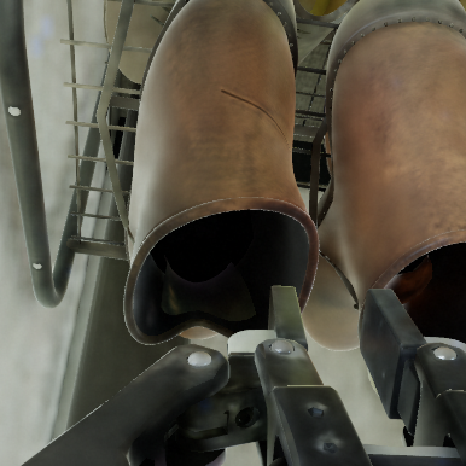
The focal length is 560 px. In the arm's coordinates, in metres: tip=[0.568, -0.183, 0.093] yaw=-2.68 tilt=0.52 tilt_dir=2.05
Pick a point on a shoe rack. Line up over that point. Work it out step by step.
Shoe rack: pixel (17, 85)
Where the gripper would land: (290, 16)
Error right in the image ≈ -0.130 m
Error up in the image ≈ -0.003 m
Image right, in the arm's axes = (cos(yaw), sin(yaw)) = (cos(-2.68), sin(-2.68)) = (-0.895, -0.445)
Image up, in the arm's axes = (-sin(yaw), cos(yaw)) = (0.445, -0.895)
Move = error right · image right + error up · image up = -0.130 · (-0.895, -0.445) + (-0.003) · (0.445, -0.895) = (0.115, 0.061) m
Target = tip + move = (0.568, -0.183) + (0.115, 0.061) = (0.683, -0.122) m
Length of the move = √(0.115² + 0.061²) = 0.130 m
Lined up to begin with (within 0.02 m)? 0.130 ≥ 0.02, so no
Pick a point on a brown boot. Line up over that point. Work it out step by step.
Brown boot: pixel (214, 260)
Where the gripper would land: (290, 16)
Error right in the image ≈ -0.041 m
Error up in the image ≈ -0.195 m
Image right, in the arm's axes = (cos(yaw), sin(yaw)) = (cos(-2.68), sin(-2.68)) = (-0.895, -0.445)
Image up, in the arm's axes = (-sin(yaw), cos(yaw)) = (0.445, -0.895)
Move = error right · image right + error up · image up = -0.041 · (-0.895, -0.445) + (-0.195) · (0.445, -0.895) = (-0.050, 0.193) m
Target = tip + move = (0.568, -0.183) + (-0.050, 0.193) = (0.518, 0.010) m
Length of the move = √((-0.050)² + 0.193²) = 0.199 m
Lined up to begin with (within 0.02 m)? 0.199 ≥ 0.02, so no
